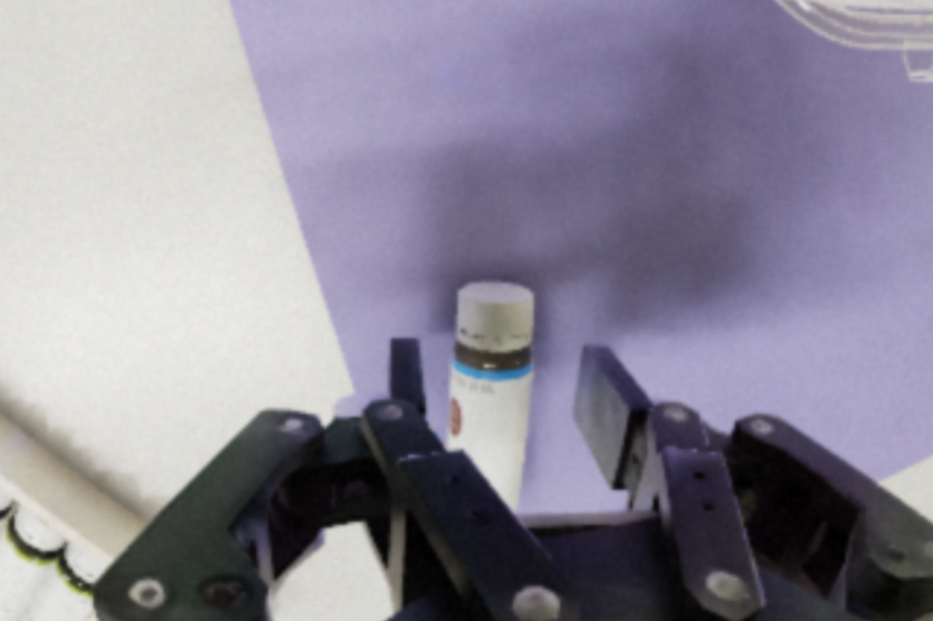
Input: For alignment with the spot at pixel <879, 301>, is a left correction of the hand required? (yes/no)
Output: no
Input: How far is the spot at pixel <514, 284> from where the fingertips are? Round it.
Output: 3 cm
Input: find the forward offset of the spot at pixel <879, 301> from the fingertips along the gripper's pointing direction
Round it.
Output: 3 cm
